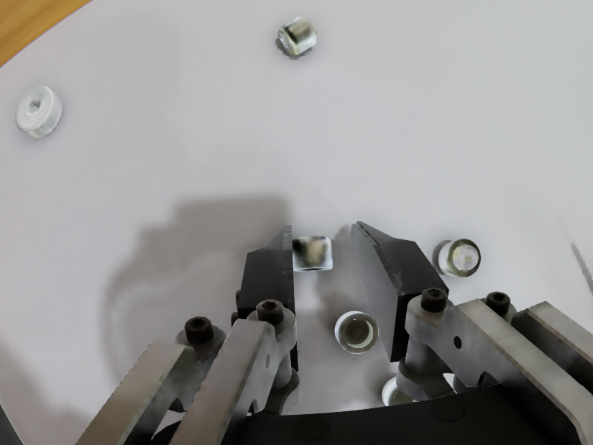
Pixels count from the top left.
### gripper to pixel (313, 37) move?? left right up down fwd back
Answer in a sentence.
Move 0.001 m to the left, 0.073 m up and 0.038 m forward.

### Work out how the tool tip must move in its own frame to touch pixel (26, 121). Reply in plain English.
0.136 m to the left, 0.045 m up and 0.023 m forward to reach pixel (26, 121).

